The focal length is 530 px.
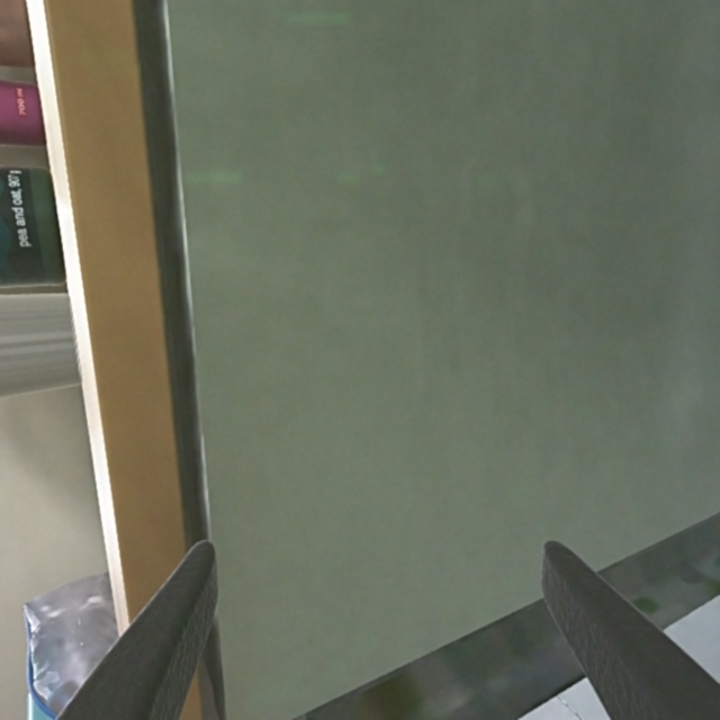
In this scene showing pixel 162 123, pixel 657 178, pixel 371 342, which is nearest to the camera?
pixel 162 123

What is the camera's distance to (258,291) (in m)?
0.192

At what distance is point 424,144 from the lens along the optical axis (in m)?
0.211

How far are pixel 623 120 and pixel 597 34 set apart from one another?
0.143ft

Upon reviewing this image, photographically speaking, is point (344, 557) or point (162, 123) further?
point (344, 557)

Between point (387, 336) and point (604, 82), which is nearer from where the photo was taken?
point (387, 336)

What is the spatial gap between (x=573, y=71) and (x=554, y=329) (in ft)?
0.396

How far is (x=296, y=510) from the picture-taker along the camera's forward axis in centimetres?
22.2

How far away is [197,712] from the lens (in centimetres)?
22.2

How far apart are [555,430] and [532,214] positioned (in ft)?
0.398

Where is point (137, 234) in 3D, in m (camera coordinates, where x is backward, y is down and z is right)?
(-0.168, -0.040, -0.071)

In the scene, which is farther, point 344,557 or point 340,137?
point 344,557

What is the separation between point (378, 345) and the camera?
0.223 m

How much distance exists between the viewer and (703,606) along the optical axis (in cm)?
43.6

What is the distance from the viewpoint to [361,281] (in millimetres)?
212

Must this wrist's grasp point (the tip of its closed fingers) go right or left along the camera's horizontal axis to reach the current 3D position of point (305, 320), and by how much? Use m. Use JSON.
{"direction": "left", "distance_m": 0.027}

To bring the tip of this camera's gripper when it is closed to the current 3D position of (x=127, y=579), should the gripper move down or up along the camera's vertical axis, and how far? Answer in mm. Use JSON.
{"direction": "down", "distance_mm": 29}

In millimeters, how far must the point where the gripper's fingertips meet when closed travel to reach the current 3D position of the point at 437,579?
159

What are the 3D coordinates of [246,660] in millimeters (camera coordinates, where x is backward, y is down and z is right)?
(-228, 131, -49)

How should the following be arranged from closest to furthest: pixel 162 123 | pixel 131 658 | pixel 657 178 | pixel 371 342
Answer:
pixel 131 658, pixel 162 123, pixel 371 342, pixel 657 178

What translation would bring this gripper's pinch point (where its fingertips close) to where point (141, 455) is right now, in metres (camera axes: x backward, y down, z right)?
(-0.050, -0.018, -0.082)

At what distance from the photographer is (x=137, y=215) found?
16.7 centimetres

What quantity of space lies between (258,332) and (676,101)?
25.7 cm

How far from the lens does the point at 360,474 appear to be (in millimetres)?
235

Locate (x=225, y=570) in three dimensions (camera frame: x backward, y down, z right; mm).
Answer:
(-213, 85, -54)

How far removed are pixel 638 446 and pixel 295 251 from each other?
0.884ft

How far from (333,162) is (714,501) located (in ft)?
1.340
